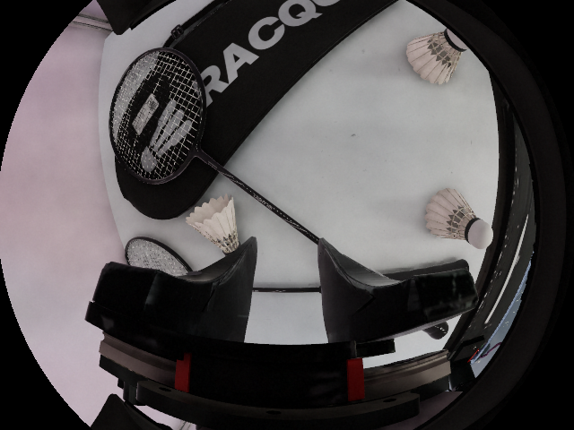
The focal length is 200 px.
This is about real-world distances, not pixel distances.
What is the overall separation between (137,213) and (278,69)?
13.57 inches

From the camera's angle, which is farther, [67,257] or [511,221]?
[67,257]

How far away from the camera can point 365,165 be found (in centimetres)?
19.9

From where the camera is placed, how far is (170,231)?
29.8 cm

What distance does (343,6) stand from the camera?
0.131m

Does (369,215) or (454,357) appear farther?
(454,357)

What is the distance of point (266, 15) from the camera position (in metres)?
0.154

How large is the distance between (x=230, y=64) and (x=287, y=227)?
0.705 ft

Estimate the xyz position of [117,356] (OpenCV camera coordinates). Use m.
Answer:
(-0.038, 0.032, 0.025)

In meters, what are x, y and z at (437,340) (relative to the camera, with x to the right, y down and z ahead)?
(0.289, 0.243, 0.253)

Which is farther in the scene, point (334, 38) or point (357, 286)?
point (334, 38)

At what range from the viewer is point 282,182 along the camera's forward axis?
227 millimetres

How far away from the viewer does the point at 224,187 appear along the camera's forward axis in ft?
0.810

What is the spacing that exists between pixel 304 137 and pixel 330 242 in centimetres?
12.6

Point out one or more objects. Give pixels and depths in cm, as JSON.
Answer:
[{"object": "black badminton racket", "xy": [195, 150], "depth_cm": 20.5}, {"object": "white shuttlecock", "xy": [223, 222], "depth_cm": 21.5}]

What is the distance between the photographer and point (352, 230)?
0.744ft

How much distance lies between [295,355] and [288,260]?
0.782 feet

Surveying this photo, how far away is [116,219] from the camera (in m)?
0.341
